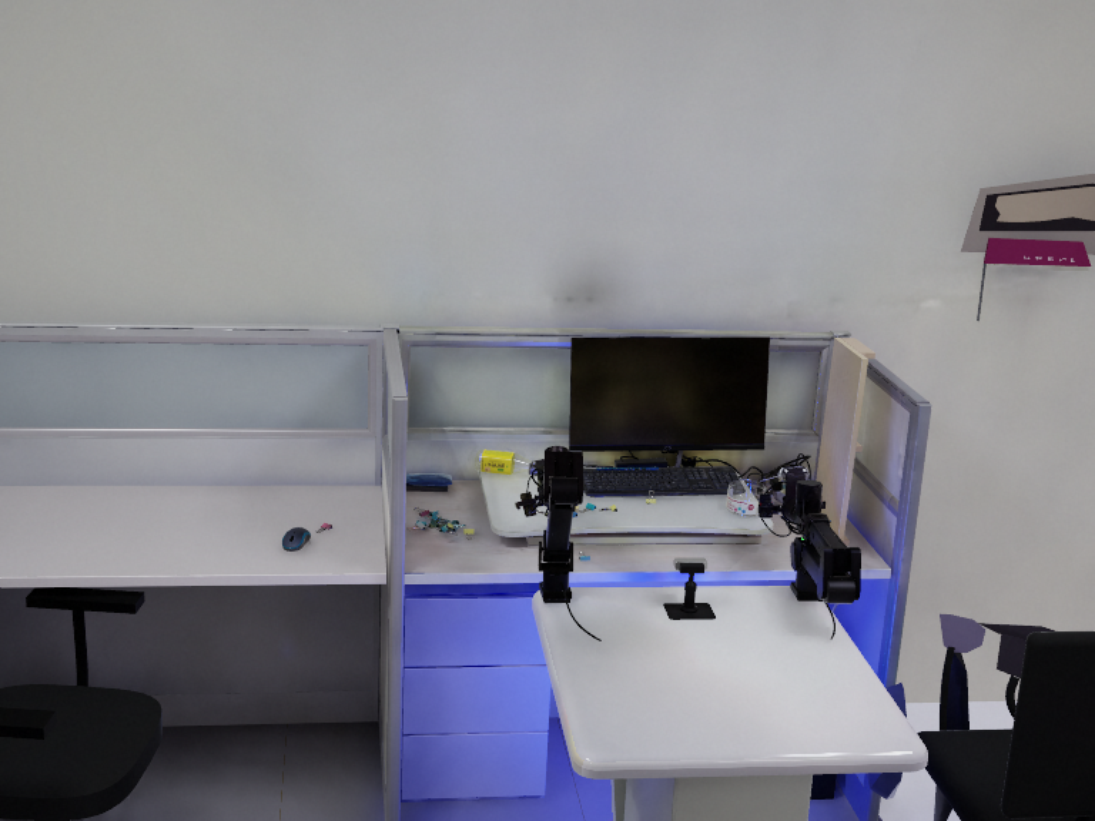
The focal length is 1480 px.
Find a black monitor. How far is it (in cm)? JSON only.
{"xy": [660, 375], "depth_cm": 404.8}
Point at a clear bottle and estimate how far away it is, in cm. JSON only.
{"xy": [488, 459], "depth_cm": 408.3}
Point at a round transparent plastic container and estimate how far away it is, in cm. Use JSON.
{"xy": [749, 498], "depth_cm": 386.0}
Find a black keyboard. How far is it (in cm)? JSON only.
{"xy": [648, 479], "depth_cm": 403.7}
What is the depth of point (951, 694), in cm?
366.0
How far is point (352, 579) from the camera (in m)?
3.57
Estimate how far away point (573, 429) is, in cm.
406.8
